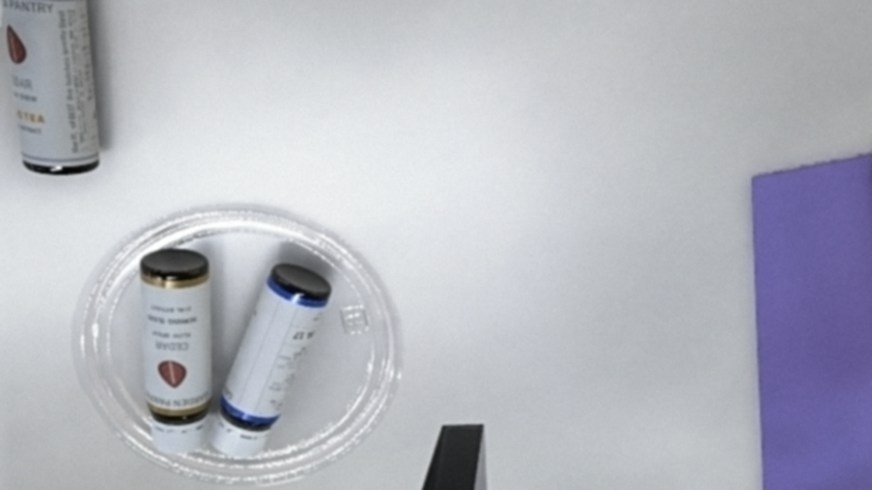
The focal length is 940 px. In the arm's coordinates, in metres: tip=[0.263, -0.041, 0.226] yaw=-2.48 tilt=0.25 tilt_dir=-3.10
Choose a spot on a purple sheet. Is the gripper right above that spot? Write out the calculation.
Purple sheet: pixel (841, 485)
Going straight down, the gripper lands at: (515, 140)
Error right in the image ~ 0.160 m
Error up in the image ~ -0.183 m
Image right, in the arm's axes = (cos(yaw), sin(yaw)) = (cos(-2.48), sin(-2.48)) = (-0.789, -0.614)
Image up, in the arm's axes = (-sin(yaw), cos(yaw)) = (0.614, -0.789)
Move = error right * image right + error up * image up = 0.160 * (-0.789, -0.614) + (-0.183) * (0.614, -0.789) = (-0.239, 0.046) m
Goal = tip + move = (0.263, -0.041) + (-0.239, 0.046) = (0.024, 0.005) m
Length of the move = sqrt((-0.239)**2 + 0.046**2) = 0.243 m
Lined up (within 0.02 m)? 0.243 >= 0.02, so no
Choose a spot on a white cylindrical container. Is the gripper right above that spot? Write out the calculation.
White cylindrical container: pixel (30, 10)
Going straight down, the gripper lands at: (515, 140)
Error right in the image ~ -0.153 m
Error up in the image ~ 0.056 m
Image right, in the arm's axes = (cos(yaw), sin(yaw)) = (cos(-2.48), sin(-2.48)) = (-0.789, -0.614)
Image up, in the arm's axes = (-sin(yaw), cos(yaw)) = (0.614, -0.789)
Move = error right * image right + error up * image up = -0.153 * (-0.789, -0.614) + 0.056 * (0.614, -0.789) = (0.155, 0.050) m
Goal = tip + move = (0.263, -0.041) + (0.155, 0.050) = (0.418, 0.009) m
Length of the move = sqrt(0.155**2 + 0.050**2) = 0.163 m
Lined up (within 0.02 m)? 0.163 >= 0.02, so no
